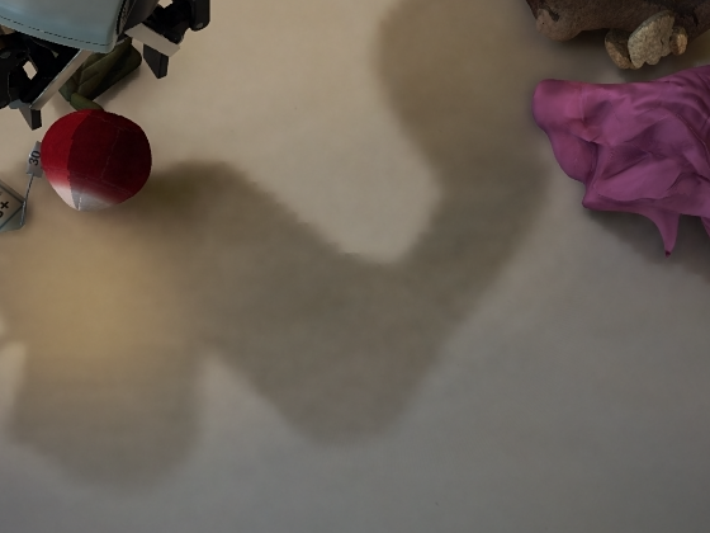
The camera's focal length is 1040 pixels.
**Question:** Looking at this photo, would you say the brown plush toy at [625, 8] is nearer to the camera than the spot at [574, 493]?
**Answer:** No.

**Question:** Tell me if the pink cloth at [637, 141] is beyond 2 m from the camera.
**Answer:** No.

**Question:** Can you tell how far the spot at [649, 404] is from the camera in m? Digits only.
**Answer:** 0.823

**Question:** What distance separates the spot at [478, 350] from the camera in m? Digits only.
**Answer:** 0.808

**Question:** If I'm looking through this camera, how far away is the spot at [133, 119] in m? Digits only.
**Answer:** 0.821

